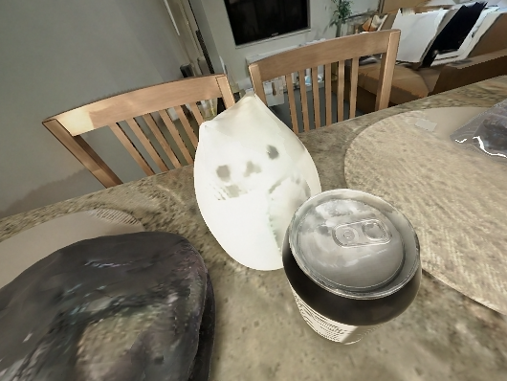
Confirm or deny: the black drink can located at x=365, y=274 is wider than 8 centimeters. Write 1 for yes and 0 for no.

0

Let me know the depth of the wooden chair located at x=359, y=46. (Unit: centimetres)

55.9

Give me the depth of the black drink can located at x=365, y=274. (Unit: centimetres)

7.3

